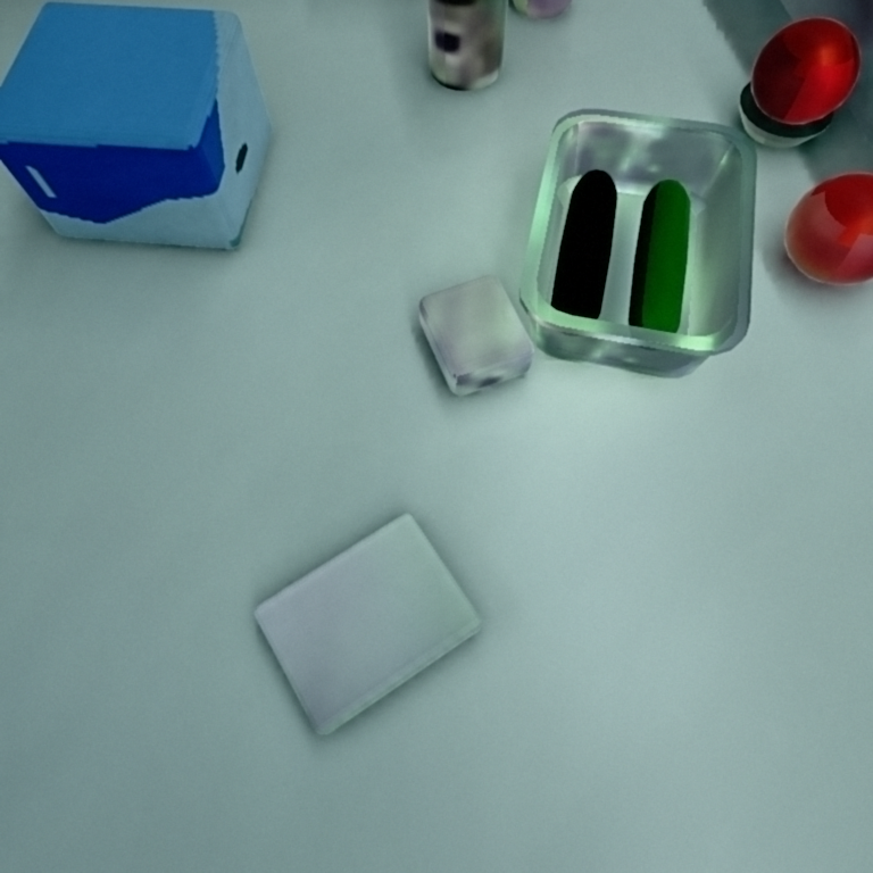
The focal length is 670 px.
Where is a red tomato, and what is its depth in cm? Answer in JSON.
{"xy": [815, 86], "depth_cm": 47.2}
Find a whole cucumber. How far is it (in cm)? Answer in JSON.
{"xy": [657, 273], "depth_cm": 44.1}
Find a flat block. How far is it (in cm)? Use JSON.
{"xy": [365, 646], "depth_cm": 36.5}
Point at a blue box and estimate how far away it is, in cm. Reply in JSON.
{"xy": [163, 101], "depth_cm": 42.4}
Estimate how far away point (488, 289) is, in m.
0.445
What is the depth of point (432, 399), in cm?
44.8
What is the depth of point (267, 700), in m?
0.374
